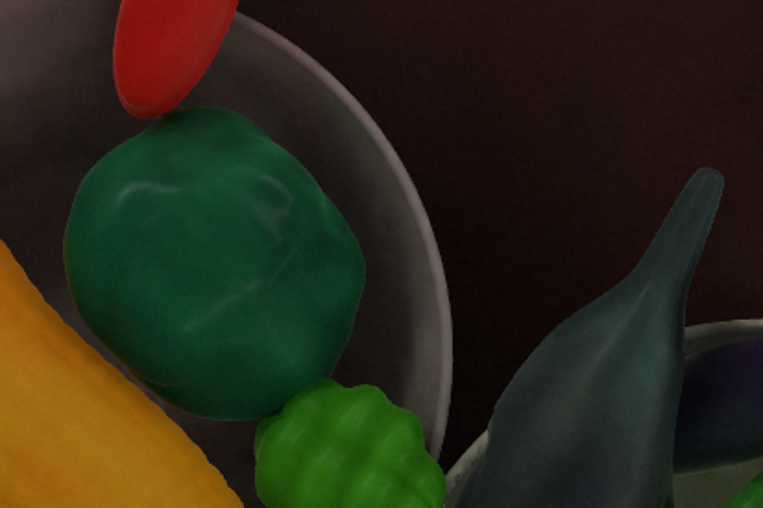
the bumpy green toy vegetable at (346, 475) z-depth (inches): 13
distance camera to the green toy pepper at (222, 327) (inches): 13
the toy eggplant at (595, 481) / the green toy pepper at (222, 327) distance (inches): 3
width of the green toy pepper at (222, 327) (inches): 2
